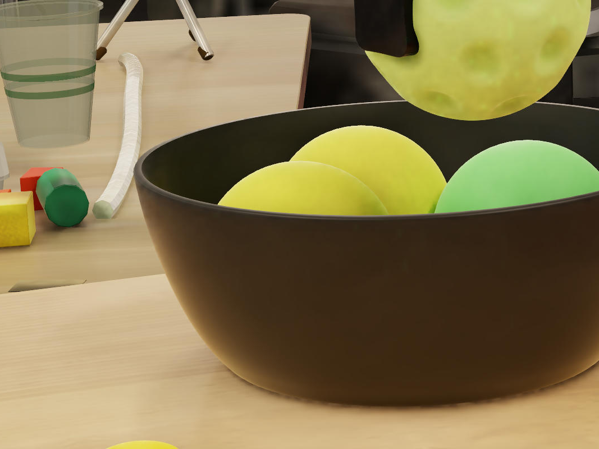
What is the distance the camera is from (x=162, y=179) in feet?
2.32

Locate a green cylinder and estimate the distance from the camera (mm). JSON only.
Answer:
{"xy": [55, 188], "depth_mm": 1561}

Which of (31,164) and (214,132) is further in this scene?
(31,164)

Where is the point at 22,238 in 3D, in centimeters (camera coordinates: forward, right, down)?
(152.3, -19.1, 1.0)

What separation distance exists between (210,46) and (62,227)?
0.68 metres

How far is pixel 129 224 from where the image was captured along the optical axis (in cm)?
157.3

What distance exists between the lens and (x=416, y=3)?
58.8 cm

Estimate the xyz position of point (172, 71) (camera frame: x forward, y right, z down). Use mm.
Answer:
(2180, -125, -151)

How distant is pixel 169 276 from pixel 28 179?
965mm

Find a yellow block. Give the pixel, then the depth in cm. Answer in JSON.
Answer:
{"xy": [11, 216], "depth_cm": 151.8}

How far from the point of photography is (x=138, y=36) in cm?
241.0

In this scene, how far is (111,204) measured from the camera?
1.59 m

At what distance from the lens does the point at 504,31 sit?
0.58 metres

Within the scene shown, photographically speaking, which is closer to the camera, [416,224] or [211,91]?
[416,224]

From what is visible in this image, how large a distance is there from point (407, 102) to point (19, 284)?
70.3cm

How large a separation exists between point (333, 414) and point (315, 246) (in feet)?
0.18

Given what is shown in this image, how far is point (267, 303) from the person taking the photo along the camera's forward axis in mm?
628

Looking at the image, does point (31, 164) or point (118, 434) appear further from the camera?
point (31, 164)

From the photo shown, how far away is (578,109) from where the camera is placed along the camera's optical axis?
738mm
